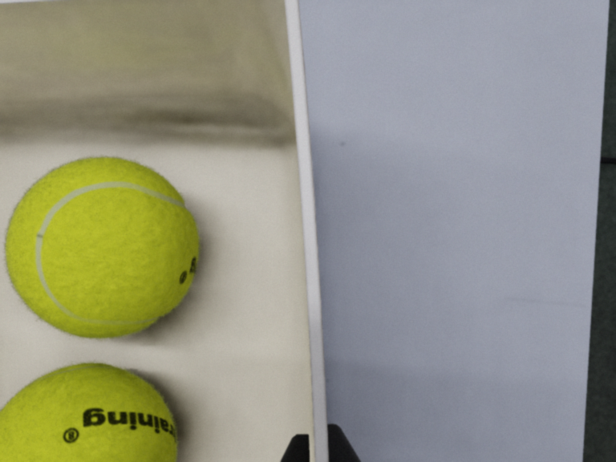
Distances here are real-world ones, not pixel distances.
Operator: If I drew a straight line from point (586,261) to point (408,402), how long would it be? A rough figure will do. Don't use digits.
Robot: ten centimetres
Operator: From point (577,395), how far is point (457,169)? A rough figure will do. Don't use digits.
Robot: eleven centimetres
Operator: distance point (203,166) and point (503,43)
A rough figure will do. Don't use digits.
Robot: fourteen centimetres
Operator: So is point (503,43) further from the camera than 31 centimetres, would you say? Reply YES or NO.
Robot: NO
